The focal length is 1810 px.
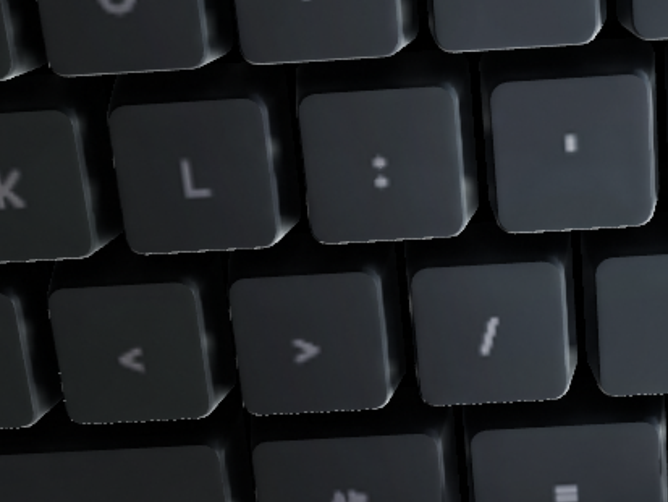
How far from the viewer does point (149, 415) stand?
0.194 m

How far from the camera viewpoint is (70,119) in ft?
0.601

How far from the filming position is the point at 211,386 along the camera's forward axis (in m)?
0.193

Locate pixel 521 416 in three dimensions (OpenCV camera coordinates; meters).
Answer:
(0.020, 0.018, 0.193)

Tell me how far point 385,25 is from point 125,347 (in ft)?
0.147

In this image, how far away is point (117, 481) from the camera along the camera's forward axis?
19.9 centimetres

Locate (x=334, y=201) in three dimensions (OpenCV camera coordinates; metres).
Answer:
(0.000, -0.005, 0.183)

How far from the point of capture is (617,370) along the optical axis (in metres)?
0.187

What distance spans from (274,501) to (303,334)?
0.81 inches

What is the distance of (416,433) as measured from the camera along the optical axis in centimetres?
19.3

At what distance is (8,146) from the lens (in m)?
0.185

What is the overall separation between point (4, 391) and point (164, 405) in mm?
17

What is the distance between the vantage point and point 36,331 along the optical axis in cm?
19.7

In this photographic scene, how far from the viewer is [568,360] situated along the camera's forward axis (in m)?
0.189

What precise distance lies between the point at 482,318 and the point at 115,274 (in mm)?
39

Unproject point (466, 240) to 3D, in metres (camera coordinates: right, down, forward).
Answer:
(0.014, -0.001, 0.190)
